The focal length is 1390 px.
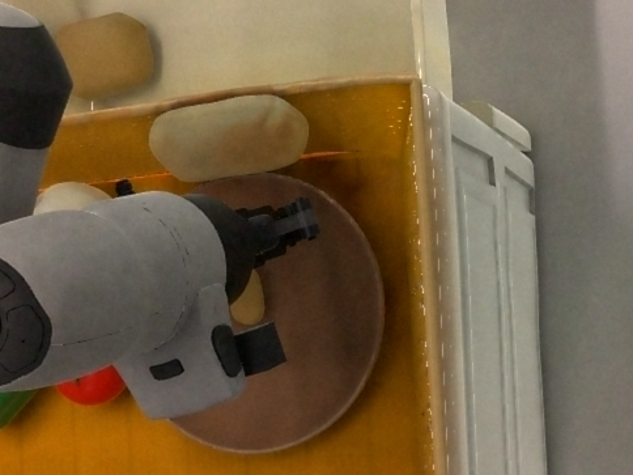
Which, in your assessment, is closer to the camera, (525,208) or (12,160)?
(12,160)

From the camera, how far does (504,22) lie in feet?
4.25

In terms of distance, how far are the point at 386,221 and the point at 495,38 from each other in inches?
15.27

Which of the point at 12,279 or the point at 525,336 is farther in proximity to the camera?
the point at 525,336

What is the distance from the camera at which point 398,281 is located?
37.97 inches

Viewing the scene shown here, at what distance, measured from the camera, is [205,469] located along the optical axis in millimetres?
999

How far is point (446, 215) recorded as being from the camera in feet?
3.19

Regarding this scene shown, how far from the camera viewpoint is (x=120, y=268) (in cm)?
70.4

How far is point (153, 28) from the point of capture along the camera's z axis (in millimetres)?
1233

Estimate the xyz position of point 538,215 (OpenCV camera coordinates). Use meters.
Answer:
(0.202, -0.020, 1.266)

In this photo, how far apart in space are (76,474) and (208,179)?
0.24 meters

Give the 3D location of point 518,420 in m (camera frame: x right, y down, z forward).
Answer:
(0.167, 0.151, 1.138)

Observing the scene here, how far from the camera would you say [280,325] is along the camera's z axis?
0.99 m

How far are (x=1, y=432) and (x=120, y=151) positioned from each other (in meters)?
0.24

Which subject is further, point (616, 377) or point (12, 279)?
point (616, 377)

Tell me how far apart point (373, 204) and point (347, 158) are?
39mm

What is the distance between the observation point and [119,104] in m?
1.24
